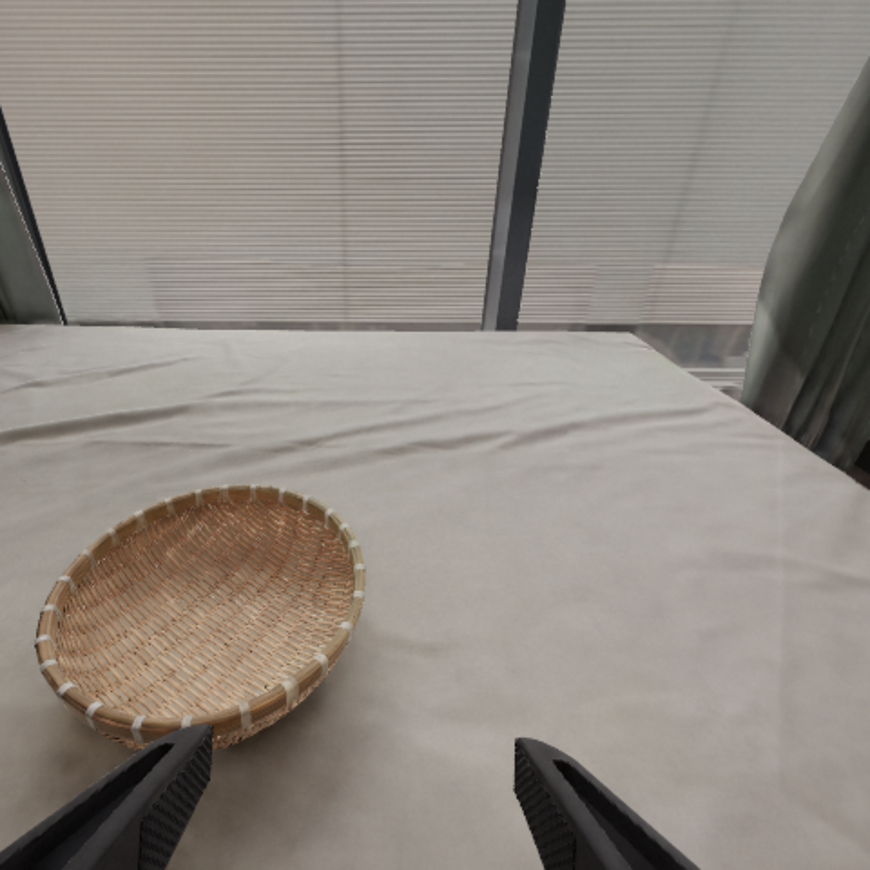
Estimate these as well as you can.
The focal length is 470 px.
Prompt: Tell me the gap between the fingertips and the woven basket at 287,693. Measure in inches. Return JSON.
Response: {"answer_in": 11.3}

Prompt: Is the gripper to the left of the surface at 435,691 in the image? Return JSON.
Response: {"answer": true}

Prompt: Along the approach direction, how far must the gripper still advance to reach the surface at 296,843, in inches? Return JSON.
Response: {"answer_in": 9.9}

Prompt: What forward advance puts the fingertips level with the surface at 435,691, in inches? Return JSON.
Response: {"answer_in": 13.7}

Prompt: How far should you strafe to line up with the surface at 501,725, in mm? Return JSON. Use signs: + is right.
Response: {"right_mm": 105}

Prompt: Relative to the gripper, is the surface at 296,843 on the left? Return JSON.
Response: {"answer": true}

